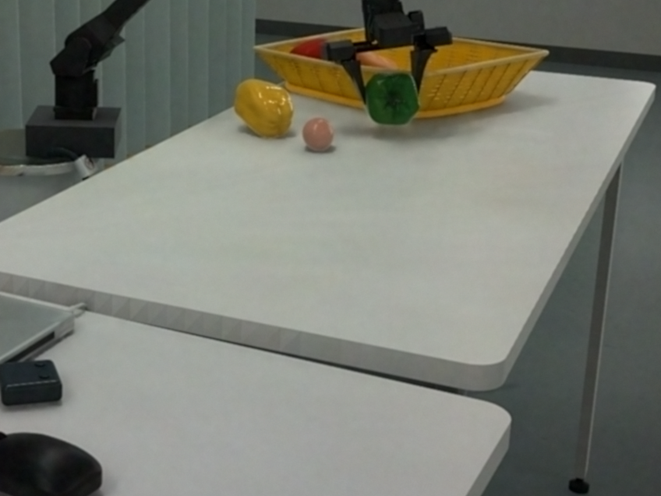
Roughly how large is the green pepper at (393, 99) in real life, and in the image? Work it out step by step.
True span ≈ 7.7 cm
Endpoints: (365, 99), (418, 99)
Apparent span = 418 - 365 = 53 px
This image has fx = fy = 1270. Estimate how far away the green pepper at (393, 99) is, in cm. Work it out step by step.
Distance from the camera = focal length * true span / apparent span = 1270 * 7.7 / 53 = 184.5 cm
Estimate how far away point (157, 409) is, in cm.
105.8
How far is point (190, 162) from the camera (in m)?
1.733
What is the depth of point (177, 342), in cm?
119.2
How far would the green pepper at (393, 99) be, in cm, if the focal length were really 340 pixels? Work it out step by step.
Distance from the camera = focal length * true span / apparent span = 340 * 7.7 / 53 = 49.4 cm
